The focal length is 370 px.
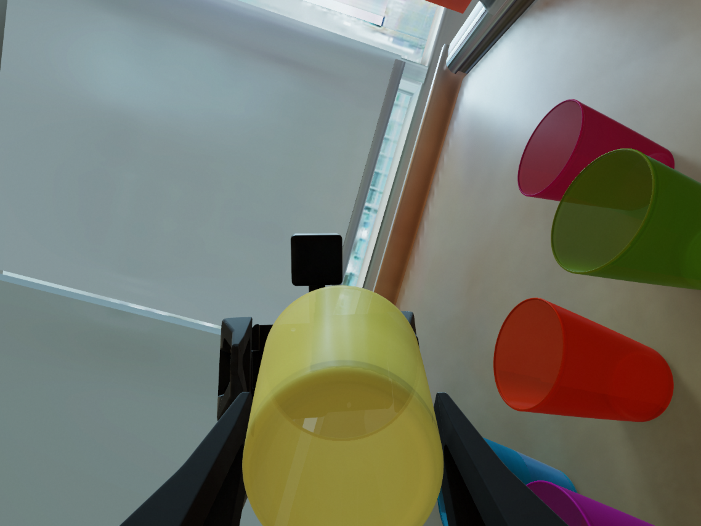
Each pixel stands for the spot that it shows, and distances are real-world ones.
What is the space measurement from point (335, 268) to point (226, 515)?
0.692ft

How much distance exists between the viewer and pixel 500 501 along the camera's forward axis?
0.078 m

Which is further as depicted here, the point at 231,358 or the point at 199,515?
the point at 231,358

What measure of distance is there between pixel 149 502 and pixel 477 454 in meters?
0.075

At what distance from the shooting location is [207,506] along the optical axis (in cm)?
8.4

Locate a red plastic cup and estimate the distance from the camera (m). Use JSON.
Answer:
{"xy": [601, 374], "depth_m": 0.223}

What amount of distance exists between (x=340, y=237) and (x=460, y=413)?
0.206m

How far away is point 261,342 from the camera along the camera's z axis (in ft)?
0.909

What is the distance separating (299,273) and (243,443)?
7.62 inches

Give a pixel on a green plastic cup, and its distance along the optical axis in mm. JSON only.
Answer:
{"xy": [628, 191], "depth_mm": 249}

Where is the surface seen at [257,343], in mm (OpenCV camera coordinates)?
(-68, 60, 269)

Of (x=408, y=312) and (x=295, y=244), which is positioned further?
(x=295, y=244)

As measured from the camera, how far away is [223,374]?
0.795 feet

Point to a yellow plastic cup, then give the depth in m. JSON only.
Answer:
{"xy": [344, 480], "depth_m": 0.094}

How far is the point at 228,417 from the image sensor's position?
0.105m

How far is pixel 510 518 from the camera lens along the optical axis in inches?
2.92

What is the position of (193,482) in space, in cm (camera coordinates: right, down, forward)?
(-3.5, 4.9, 8.2)

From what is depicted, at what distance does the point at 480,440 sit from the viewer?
0.097 metres

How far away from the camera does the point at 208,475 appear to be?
0.276ft

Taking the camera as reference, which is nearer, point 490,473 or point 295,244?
point 490,473
